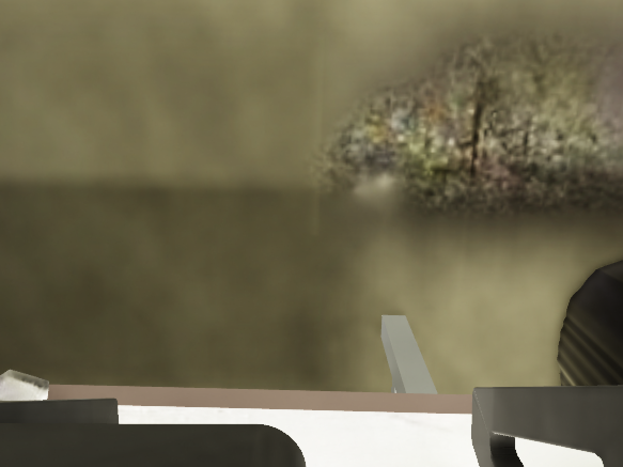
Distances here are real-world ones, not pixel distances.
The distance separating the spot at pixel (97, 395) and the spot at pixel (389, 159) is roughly 32.2 inches.
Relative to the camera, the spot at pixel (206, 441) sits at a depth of 2.5 inches.
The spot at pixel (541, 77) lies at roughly 43.5 inches from the camera.
